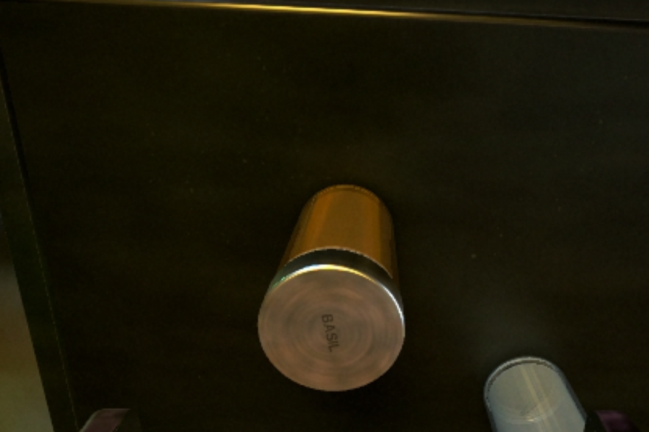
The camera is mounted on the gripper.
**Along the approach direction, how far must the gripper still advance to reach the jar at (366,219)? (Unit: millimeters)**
89 mm.

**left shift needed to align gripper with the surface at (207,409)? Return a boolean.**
True

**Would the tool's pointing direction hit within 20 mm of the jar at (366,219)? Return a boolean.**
True

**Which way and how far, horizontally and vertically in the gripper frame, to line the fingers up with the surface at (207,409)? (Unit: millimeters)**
87 mm left, 118 mm down.

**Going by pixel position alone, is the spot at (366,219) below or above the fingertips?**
Above.

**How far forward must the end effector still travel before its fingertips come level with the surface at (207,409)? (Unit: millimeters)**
135 mm forward.

